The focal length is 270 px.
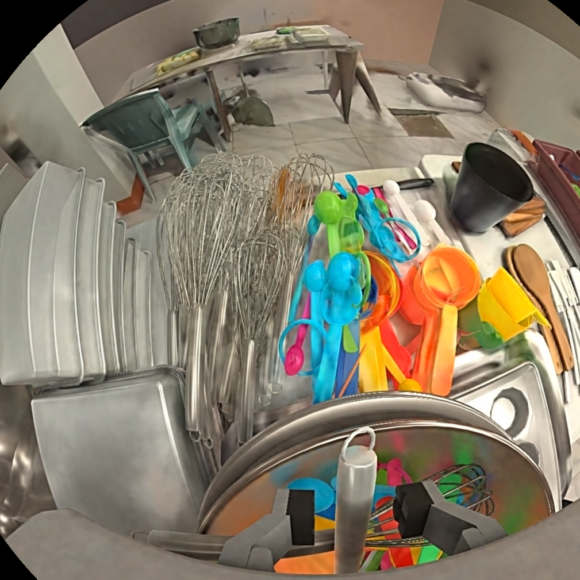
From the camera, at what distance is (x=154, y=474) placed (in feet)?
0.592

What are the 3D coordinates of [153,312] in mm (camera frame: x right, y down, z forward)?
(-204, 29, 361)

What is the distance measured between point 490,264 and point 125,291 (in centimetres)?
54.5

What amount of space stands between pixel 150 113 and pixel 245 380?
1235 millimetres

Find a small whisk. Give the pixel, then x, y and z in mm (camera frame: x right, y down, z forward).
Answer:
(250, 350), at (-38, 56, 244)

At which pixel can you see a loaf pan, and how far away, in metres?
(38, 211), 0.173 metres

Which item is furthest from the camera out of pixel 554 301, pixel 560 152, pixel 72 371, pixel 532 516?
pixel 560 152

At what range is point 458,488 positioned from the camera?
0.096m

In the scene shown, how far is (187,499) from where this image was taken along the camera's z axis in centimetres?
17.4

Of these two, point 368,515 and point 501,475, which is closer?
point 368,515

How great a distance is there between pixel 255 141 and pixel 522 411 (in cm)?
186.9

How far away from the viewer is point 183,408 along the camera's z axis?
0.222 meters

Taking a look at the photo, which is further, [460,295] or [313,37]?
[313,37]

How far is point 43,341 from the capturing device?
0.533ft

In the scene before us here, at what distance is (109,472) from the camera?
0.177m

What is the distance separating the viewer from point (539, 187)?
1.317 feet

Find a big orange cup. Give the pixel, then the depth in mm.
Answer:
(444,352), 221 mm

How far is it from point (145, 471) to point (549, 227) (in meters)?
0.757

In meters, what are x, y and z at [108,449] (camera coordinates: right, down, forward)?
(-0.181, 0.146, 0.185)

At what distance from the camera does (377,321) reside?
0.234 m

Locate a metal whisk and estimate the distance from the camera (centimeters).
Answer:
(348, 514), 7.4 centimeters
